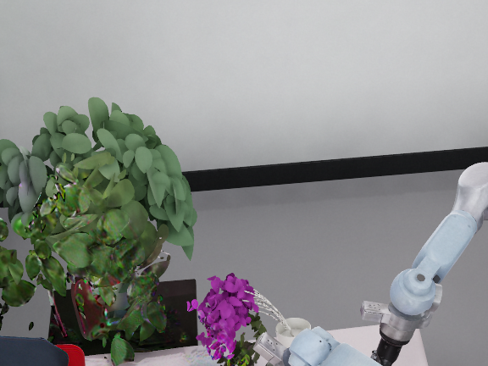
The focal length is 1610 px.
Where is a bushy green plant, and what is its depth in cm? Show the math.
Position in the image: (97, 195)
Edge pixels: (40, 269), (182, 173)
Apparent size = √((182 - 40)² + (269 - 173)²) = 171 px
Actual size ≈ 41.3 cm
Depth = focal length · actual size / apparent size = 1610 · 41.3 / 171 = 388.8 cm
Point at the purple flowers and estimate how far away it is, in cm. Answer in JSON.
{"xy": [224, 317], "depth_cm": 363.8}
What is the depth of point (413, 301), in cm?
336.9
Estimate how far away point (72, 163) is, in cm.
383.8
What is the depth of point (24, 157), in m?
3.890
